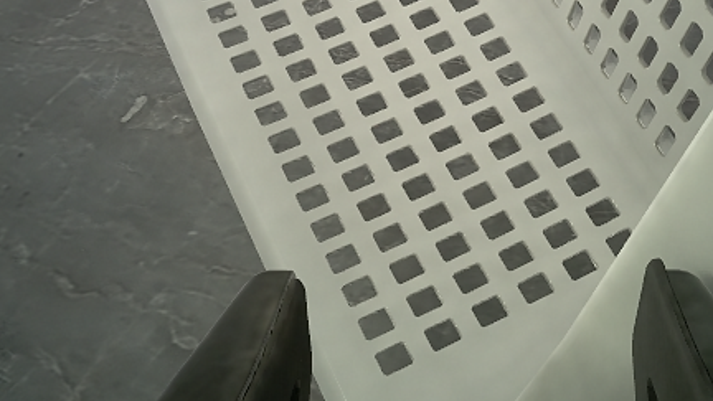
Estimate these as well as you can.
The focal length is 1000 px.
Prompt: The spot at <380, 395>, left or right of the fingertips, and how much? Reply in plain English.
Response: For the spot at <380, 395>: 21 millimetres to the left.

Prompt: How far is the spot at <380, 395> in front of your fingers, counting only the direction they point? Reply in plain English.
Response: 82 millimetres from the fingertips.

